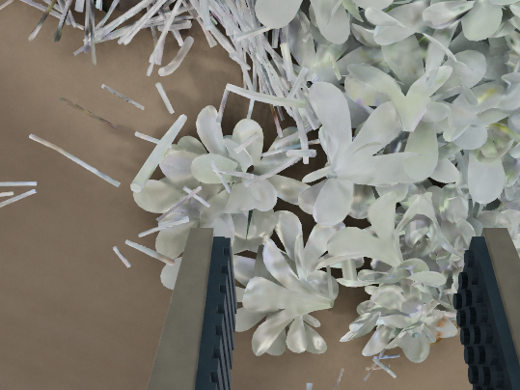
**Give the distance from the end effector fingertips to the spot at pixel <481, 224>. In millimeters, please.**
61 mm

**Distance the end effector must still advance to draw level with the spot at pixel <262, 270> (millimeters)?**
36 mm

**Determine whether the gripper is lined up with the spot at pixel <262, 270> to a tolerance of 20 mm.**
no

